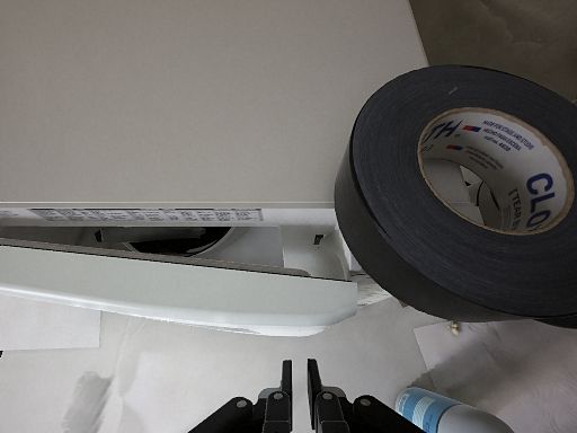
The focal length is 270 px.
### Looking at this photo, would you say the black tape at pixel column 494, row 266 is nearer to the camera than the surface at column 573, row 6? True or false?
true

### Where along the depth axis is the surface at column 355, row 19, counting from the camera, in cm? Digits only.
28.1

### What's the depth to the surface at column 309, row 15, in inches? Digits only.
11.2

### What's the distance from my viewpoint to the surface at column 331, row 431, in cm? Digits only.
11.4

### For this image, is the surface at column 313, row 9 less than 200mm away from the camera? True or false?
false

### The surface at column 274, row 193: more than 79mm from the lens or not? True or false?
true

